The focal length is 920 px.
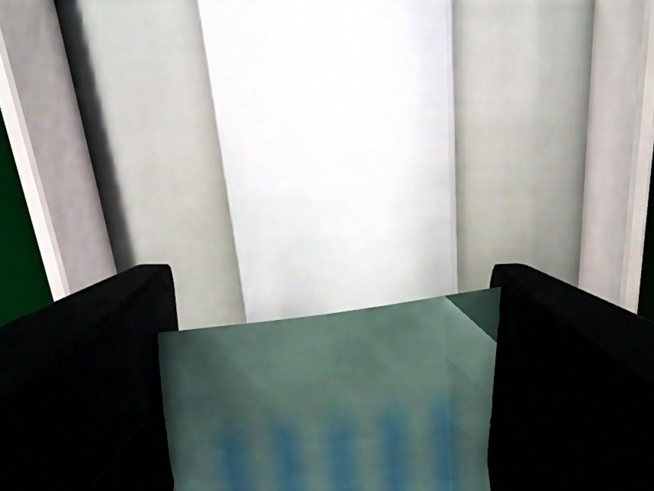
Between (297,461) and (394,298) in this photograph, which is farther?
(394,298)

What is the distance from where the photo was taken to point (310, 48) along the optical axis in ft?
0.36

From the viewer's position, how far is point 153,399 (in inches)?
2.78

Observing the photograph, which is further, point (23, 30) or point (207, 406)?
point (23, 30)

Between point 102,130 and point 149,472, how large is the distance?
6.0 cm

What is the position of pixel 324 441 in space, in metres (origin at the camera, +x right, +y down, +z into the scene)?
(0.000, 0.016, 0.076)

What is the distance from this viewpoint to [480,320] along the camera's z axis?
0.07m

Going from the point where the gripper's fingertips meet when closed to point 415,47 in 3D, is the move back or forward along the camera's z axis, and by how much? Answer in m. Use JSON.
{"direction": "forward", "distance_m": 0.029}

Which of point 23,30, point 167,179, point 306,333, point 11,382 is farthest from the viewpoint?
point 167,179

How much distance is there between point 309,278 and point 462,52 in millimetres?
37

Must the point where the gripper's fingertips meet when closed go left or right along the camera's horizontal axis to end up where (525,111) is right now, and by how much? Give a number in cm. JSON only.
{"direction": "right", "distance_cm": 2.5}

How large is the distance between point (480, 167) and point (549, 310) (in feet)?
0.21

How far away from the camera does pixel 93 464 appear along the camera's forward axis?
0.06m

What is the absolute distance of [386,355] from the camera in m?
0.07

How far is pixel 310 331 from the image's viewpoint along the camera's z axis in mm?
72

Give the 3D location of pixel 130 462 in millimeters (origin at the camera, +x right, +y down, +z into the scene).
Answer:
(-15, 16, 69)

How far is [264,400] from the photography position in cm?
7.4

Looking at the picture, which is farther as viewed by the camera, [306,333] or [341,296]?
[341,296]

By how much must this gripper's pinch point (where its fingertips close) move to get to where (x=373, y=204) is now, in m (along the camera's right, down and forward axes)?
(0.006, -0.013, 0.040)

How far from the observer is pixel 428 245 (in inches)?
4.88

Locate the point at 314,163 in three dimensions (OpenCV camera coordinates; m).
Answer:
(-0.002, -0.011, 0.118)

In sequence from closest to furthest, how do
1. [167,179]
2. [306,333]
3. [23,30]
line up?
[306,333], [23,30], [167,179]

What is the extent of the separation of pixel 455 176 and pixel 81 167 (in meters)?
0.05

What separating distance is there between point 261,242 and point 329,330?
5.2 cm

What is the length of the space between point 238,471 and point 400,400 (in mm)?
15

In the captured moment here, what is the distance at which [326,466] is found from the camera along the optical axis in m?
0.08

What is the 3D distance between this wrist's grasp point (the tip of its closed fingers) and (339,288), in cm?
4.6
